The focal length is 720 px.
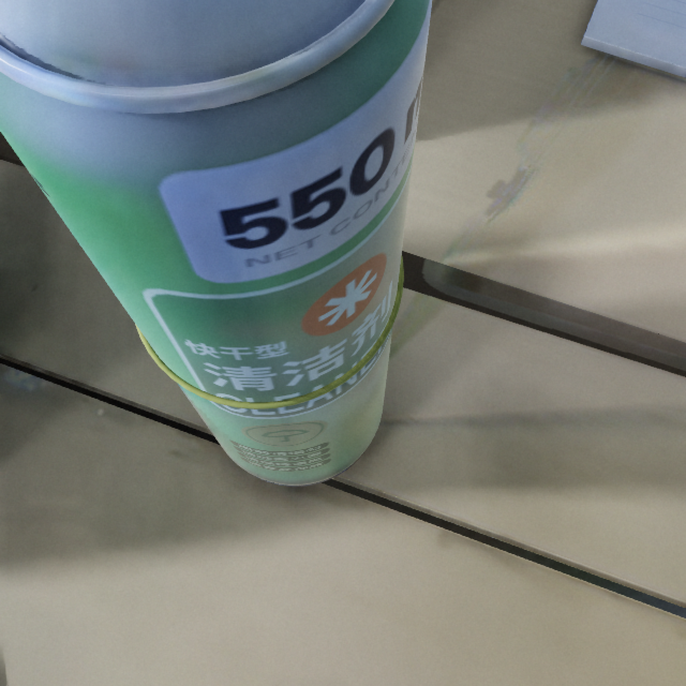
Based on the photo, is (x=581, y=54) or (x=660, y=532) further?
(x=581, y=54)

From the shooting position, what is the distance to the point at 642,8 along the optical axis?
0.357 meters

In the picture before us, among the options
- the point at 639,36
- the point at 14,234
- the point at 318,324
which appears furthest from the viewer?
the point at 639,36

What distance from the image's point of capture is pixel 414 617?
0.255m

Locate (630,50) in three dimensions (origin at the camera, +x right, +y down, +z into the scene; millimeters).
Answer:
(139, -141, 346)

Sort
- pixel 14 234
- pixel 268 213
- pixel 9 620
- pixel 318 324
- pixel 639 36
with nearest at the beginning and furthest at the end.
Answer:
pixel 268 213 < pixel 318 324 < pixel 9 620 < pixel 14 234 < pixel 639 36

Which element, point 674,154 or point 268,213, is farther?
point 674,154

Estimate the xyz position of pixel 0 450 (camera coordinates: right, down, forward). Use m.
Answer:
(-0.132, 0.042, 0.277)

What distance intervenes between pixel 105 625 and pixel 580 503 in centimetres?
17.6

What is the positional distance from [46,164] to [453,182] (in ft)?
0.834

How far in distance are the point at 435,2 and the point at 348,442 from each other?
0.823 ft

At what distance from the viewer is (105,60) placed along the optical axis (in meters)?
0.078

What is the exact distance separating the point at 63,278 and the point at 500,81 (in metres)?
0.222

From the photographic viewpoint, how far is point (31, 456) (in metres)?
0.276

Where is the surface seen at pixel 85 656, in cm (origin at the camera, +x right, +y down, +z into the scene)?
(-9.0, 10.9, 25.0)

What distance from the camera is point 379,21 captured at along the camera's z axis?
86 millimetres

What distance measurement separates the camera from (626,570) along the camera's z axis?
0.254 m

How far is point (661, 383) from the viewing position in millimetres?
280

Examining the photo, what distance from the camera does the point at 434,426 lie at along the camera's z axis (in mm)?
276

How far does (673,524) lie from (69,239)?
0.269 meters

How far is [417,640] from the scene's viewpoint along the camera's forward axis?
25.2 centimetres

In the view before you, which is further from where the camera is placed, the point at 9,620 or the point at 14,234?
the point at 14,234

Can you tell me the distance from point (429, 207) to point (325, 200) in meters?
0.227
